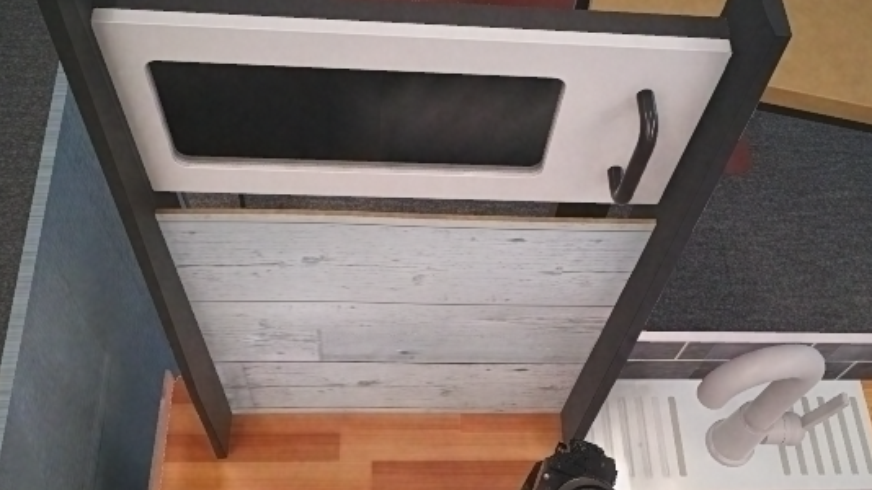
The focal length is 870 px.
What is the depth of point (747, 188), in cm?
170.9
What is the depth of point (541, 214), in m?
1.626
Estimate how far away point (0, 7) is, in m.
1.721
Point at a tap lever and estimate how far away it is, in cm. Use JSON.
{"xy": [791, 438], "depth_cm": 83.1}
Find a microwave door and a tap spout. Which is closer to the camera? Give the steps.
Microwave door: pixel (338, 102), depth ~ 47.4 cm
Tap spout: pixel (791, 371), depth ~ 67.5 cm
Depths: 47.4 < 67.5
Closer: microwave door
